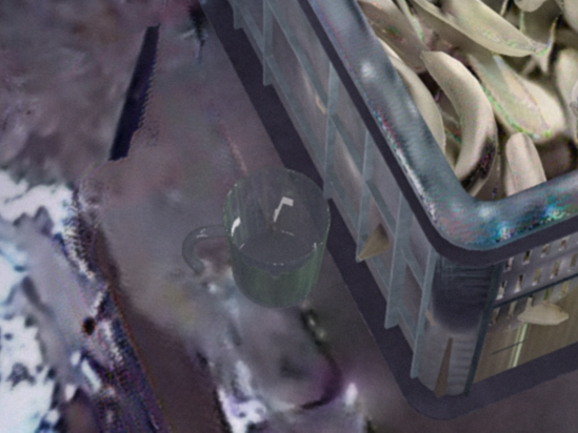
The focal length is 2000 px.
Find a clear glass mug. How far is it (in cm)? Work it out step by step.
Position in the image: (278, 269)
Opposite edges: (237, 285), (297, 172)
Size in the image = sqrt((297 - 237)^2 + (285 - 172)^2) = 128 px
Actual size ≈ 10.1 cm
Distance from the camera = focal length * actual size / size in the image = 2000 * 10.1 / 128 = 157.8 cm
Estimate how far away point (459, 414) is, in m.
1.469
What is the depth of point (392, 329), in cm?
150.2
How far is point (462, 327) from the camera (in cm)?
137.8
